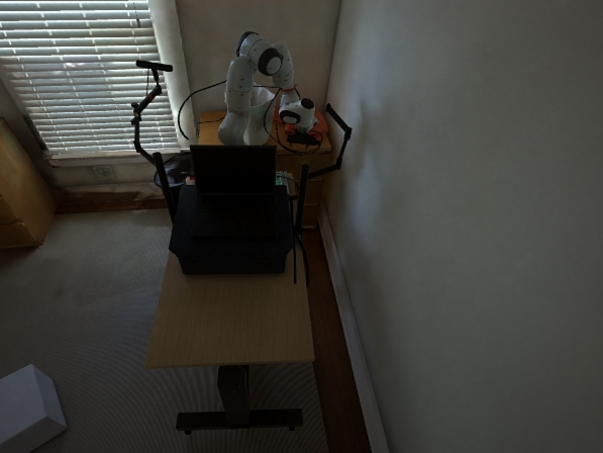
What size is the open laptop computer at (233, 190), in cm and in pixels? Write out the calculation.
Physical span ≈ 37.8 cm
Endpoints: (233, 144), (233, 238)
Span in pixels = 238 - 144 = 94 px
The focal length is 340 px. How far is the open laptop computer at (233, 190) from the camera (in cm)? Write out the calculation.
Distance from the camera = focal length × physical span / span in pixels = 340 × 37.8 / 94 = 136.7 cm
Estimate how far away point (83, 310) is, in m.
2.140
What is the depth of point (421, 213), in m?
1.167
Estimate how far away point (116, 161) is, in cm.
249.2
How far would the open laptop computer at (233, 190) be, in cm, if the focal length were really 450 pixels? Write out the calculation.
Distance from the camera = focal length × physical span / span in pixels = 450 × 37.8 / 94 = 181.0 cm
